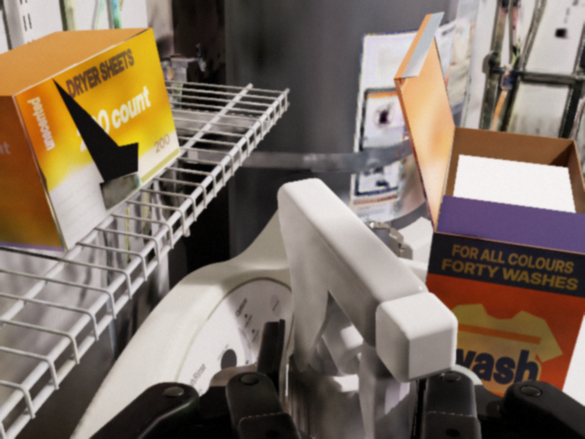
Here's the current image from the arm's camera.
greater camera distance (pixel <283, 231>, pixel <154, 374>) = Pixel <154, 374>.
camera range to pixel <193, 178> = 152.4cm.
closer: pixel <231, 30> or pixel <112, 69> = Pixel <112, 69>.
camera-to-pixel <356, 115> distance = 116.2cm.
